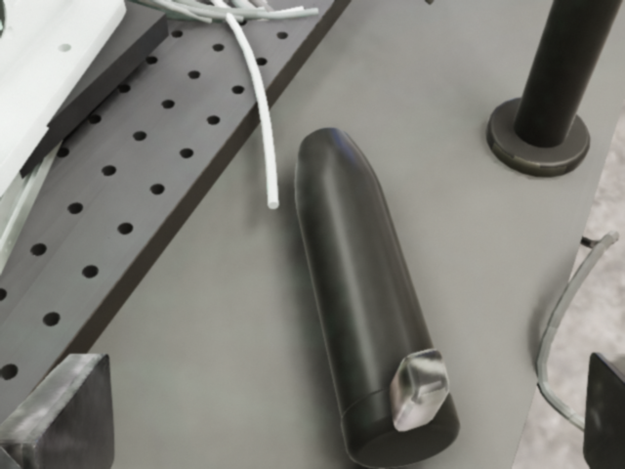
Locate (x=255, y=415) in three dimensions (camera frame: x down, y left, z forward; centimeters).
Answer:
(6.9, 2.2, 28.5)

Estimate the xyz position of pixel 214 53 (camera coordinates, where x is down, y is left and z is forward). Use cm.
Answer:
(-9.6, 5.2, 39.6)

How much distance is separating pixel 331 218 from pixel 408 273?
38mm

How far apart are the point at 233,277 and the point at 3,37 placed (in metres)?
0.138

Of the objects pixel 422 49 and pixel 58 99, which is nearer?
pixel 58 99

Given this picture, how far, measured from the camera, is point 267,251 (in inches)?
13.18

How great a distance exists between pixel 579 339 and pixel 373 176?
1187 mm

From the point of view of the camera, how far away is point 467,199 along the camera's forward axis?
35.9cm

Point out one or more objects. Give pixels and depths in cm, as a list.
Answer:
- black cylinder [375,336]: 26.3 cm

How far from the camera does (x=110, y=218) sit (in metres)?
0.322

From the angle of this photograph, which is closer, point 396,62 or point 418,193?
point 418,193

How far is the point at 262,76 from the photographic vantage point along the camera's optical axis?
0.386 metres

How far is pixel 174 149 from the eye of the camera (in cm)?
35.0

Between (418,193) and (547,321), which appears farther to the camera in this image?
(418,193)

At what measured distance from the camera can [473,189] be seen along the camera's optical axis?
0.364 metres

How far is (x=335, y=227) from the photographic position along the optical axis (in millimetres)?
296

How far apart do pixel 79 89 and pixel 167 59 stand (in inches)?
2.92

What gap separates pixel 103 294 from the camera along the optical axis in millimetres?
298
